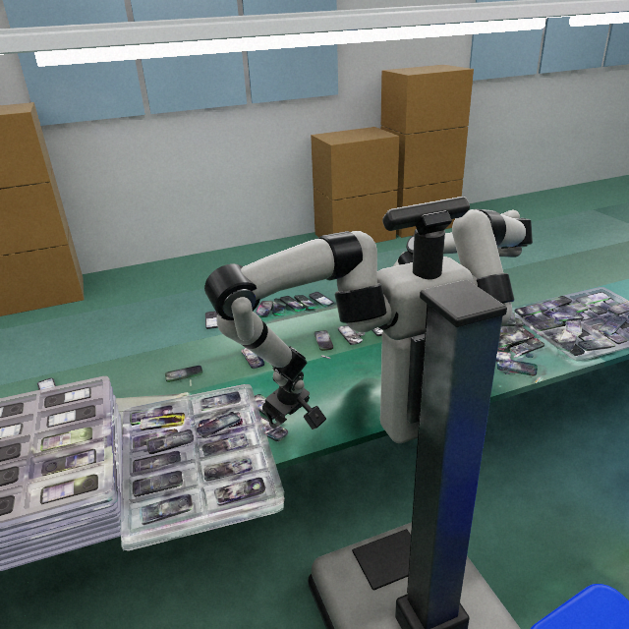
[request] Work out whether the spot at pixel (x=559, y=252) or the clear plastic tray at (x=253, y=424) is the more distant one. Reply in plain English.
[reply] The spot at pixel (x=559, y=252), it's more distant.
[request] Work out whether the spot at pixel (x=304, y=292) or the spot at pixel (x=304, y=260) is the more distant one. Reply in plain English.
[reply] The spot at pixel (x=304, y=292), it's more distant.
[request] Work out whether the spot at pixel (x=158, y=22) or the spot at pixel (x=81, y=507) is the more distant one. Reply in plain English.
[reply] The spot at pixel (x=158, y=22), it's more distant.
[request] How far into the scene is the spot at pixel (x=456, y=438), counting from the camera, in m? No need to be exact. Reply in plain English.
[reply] Estimated at 1.1 m.
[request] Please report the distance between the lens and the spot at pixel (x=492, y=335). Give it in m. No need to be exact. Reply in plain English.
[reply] About 1.0 m from the camera.
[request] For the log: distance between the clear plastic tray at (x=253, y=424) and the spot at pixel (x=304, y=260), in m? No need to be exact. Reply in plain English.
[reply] They're about 0.6 m apart.
